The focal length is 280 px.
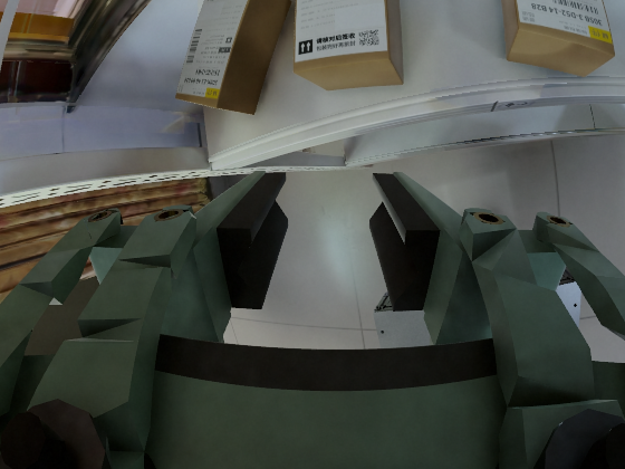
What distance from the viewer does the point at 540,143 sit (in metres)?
0.68

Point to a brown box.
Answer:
(326, 54)

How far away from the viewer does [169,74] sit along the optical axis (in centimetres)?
71.3

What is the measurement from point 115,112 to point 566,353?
116.6cm

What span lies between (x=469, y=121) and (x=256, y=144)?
0.55 meters

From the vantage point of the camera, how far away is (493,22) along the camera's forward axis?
163 mm

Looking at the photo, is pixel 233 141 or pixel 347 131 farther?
pixel 233 141

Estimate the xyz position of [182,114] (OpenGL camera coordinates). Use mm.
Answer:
(-572, 518, -1069)

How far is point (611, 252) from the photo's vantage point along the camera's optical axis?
1.952ft

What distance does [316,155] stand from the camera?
61.4 centimetres

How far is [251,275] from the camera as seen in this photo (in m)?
0.07

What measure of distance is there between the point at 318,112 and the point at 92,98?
89.8 cm

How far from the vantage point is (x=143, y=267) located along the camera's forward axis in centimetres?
3.3

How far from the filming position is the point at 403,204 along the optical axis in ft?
0.22

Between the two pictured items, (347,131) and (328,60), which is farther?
(347,131)

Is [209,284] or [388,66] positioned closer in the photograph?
[209,284]

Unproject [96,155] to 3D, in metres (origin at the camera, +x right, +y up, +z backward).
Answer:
(-0.213, 0.076, -0.214)
